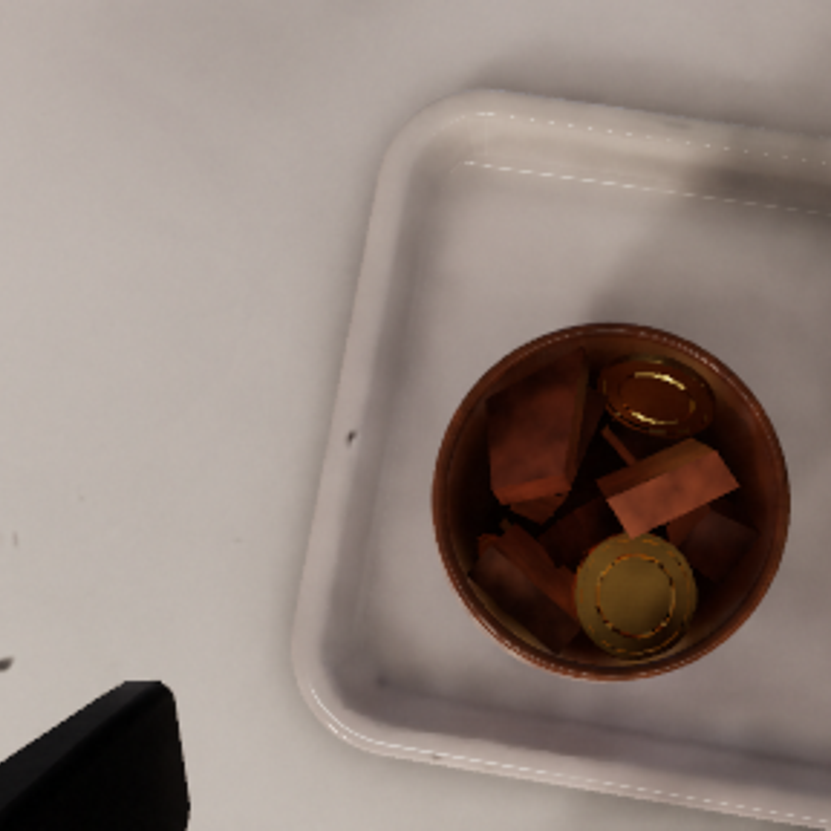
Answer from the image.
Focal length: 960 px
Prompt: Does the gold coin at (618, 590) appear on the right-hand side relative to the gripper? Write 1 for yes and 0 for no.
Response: 1

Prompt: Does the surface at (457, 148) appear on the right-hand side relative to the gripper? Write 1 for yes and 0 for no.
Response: 0

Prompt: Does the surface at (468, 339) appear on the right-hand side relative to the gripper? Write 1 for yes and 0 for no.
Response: 0

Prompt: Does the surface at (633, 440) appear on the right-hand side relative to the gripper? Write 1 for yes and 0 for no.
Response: 1

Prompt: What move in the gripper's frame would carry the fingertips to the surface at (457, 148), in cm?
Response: It's 2.8 cm left, 6.8 cm up and 16.9 cm forward.

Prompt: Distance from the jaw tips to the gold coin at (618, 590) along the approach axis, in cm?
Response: 6.5 cm.

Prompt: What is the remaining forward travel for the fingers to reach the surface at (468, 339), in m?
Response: Still 0.151 m.

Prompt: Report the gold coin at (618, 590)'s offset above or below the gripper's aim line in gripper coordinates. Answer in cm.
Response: Go 1.3 cm down.

